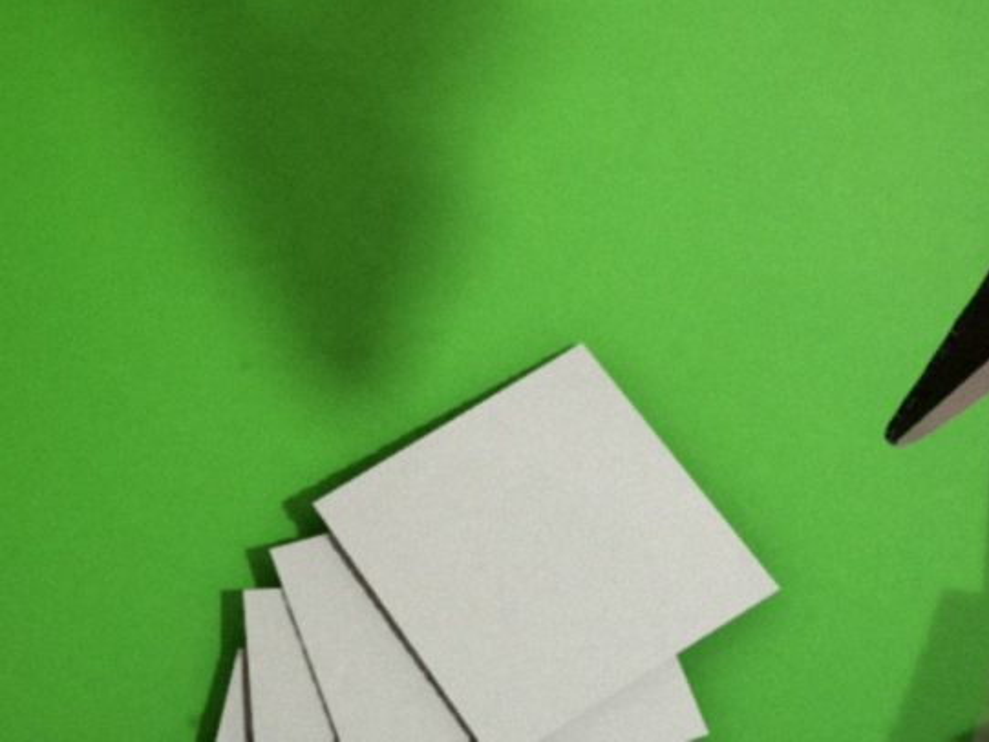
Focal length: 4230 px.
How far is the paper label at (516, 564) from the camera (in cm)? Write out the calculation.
Physical span ≈ 4.9 cm
Edges: (404, 635), (680, 462)
Span in the image = √((680 - 404)² + (635 - 462)²) = 326 px
Distance = focal length × physical span / span in the image = 4230 × 4.9 / 326 = 63.6 cm
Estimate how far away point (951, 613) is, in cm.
60.4
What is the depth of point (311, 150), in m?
0.640
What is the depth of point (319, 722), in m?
0.590
